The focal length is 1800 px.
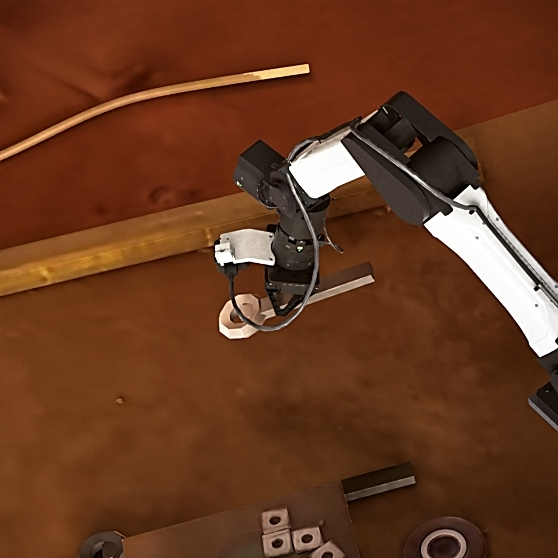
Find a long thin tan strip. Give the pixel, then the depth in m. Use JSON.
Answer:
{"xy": [114, 103], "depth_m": 2.860}

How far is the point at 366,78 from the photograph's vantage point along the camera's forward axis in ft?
9.141

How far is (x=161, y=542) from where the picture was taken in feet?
6.822

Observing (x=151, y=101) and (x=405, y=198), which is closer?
(x=405, y=198)

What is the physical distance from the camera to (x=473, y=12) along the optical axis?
2.842 m

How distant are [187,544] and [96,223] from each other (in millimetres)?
749

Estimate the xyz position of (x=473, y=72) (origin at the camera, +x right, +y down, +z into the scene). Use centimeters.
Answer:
(29.6, -31.5, 273.9)

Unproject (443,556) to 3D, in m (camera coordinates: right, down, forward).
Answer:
(0.194, 0.327, 2.114)

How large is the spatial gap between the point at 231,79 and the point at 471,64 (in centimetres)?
38.0

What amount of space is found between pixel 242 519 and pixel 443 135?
0.502 m

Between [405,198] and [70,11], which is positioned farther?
[70,11]

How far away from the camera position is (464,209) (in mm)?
1923

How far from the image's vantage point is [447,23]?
111.70 inches

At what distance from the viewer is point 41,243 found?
2627 millimetres

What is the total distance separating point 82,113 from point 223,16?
1.006 ft

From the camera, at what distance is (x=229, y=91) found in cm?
283.8

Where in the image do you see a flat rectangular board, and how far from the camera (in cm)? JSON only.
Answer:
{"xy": [221, 542], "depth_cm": 206.0}

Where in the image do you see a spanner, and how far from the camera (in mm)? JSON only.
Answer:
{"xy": [331, 286], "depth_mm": 2334}

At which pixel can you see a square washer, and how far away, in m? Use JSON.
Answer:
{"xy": [326, 548], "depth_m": 2.017}

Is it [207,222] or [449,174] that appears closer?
[449,174]

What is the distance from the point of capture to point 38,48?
9.953 feet
